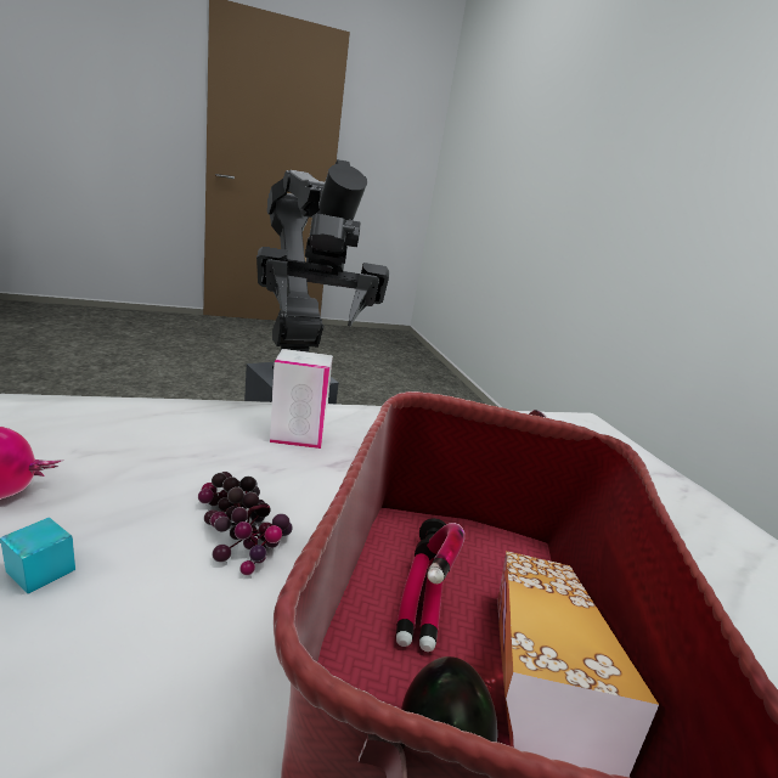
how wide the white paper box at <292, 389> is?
79 millimetres
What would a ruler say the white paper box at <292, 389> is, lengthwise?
141 millimetres
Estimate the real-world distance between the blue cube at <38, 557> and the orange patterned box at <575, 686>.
438 millimetres
